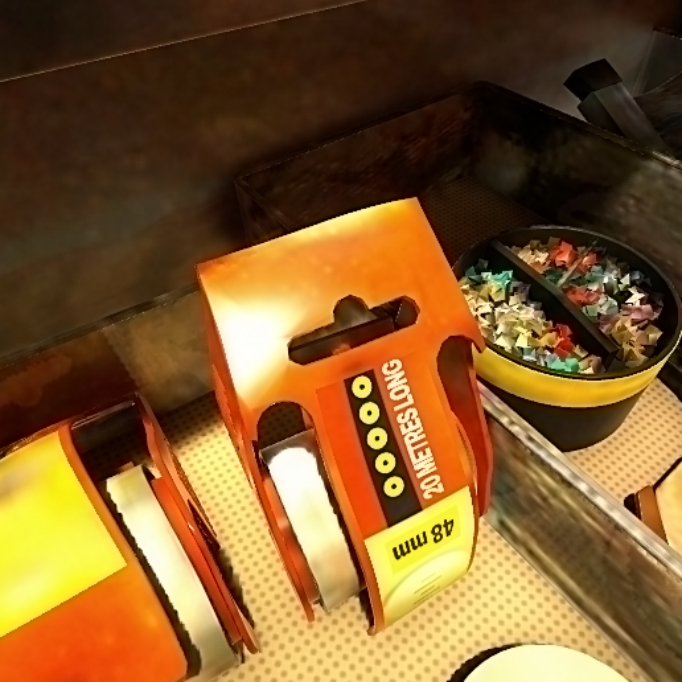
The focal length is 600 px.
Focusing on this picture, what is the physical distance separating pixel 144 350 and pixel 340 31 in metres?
0.155

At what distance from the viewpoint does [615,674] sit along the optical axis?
0.458 ft

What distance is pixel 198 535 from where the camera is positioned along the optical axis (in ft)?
0.445

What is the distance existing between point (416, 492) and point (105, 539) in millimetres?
64

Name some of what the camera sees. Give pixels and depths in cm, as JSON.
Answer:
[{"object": "packing tape holder", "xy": [23, 570], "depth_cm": 11.1}]

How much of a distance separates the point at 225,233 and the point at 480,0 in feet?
0.542

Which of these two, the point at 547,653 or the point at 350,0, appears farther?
the point at 547,653

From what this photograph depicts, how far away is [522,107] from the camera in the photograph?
0.293 m

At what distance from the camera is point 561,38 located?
33.1 centimetres

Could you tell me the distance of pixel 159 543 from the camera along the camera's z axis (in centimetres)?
13.2

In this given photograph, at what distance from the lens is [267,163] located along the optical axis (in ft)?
0.850

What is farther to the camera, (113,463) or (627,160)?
(627,160)

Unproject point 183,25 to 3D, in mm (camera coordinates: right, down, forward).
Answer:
(-23, -46, 89)

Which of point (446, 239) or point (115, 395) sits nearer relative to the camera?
point (115, 395)

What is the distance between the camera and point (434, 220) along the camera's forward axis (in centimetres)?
30.9

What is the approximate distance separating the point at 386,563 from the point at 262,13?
0.362 feet

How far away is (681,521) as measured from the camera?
0.178 metres

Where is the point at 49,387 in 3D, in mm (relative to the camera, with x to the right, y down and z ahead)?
(-91, 15, 190)
